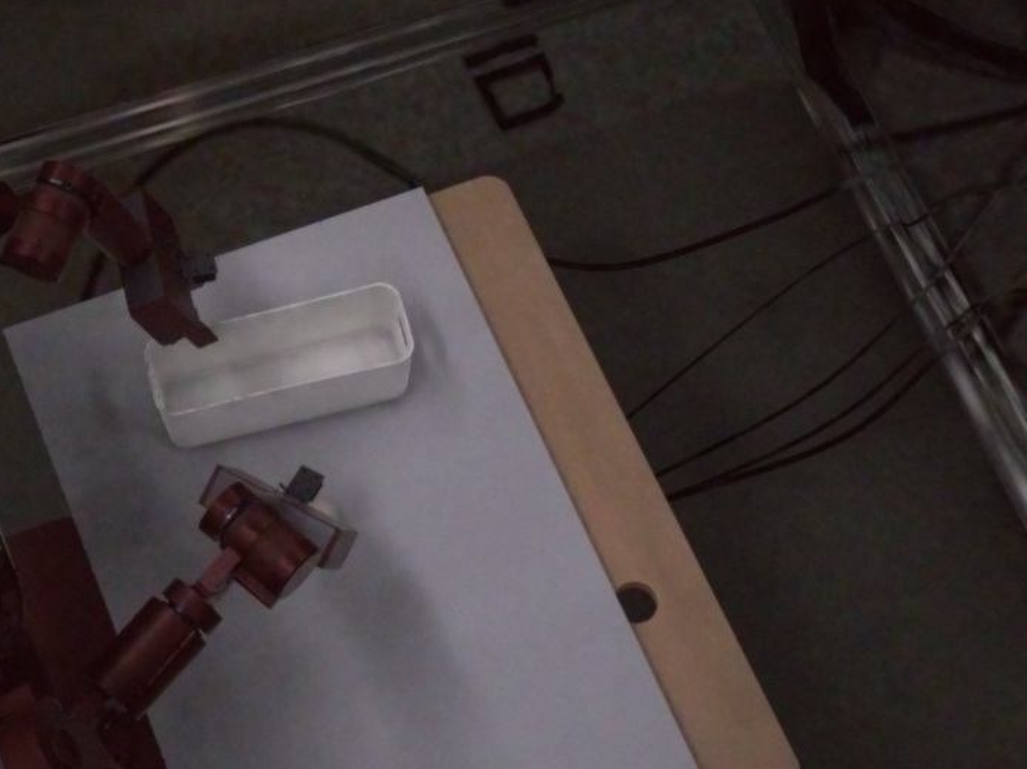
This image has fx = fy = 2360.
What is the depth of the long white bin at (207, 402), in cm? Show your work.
Real span ≈ 28.6 cm
Opposite edges: (153, 397), (410, 334)
Span in pixels = √((410 - 153)² + (397 - 334)²) = 265 px
Depth = focal length × real span / span in pixels = 2360 × 28.6 / 265 = 254.7 cm
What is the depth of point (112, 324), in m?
2.610
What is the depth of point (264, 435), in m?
2.552
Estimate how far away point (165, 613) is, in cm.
209.9
